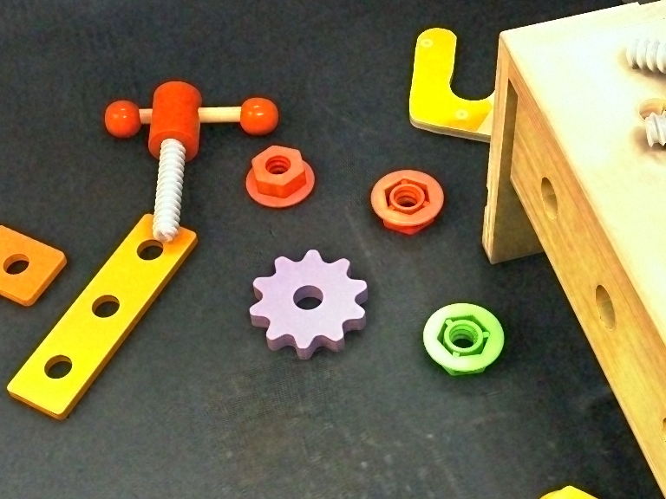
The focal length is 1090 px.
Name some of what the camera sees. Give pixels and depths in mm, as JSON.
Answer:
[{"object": "toy saw", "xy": [468, 123], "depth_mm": 549}, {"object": "vice screw", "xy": [182, 106], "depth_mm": 543}, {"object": "purple gear", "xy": [339, 320], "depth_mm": 475}, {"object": "red round nut", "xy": [432, 203], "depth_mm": 509}, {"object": "green round nut", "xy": [440, 346], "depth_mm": 460}, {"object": "toy strip", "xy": [94, 344], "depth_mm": 480}]

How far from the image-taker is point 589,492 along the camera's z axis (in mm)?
431

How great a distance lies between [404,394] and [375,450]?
2.9cm

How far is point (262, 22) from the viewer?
615 mm

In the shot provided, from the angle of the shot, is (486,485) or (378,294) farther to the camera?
(378,294)

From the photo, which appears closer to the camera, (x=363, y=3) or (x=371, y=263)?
(x=371, y=263)

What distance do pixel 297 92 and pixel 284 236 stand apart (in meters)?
0.098

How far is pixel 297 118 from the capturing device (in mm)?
567

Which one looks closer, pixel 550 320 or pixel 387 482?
pixel 387 482

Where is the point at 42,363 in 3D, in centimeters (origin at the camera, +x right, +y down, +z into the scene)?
(-12.7, 5.0, 47.5)

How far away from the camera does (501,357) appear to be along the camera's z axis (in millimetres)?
471

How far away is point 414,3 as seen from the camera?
618 mm

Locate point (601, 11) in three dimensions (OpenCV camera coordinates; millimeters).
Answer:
(102, -91, 414)

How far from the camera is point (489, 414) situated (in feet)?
1.490

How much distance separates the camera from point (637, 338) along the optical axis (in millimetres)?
357

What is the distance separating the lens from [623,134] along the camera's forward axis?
0.375 m

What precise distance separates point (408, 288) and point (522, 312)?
0.172ft

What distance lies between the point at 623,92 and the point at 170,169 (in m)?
0.228
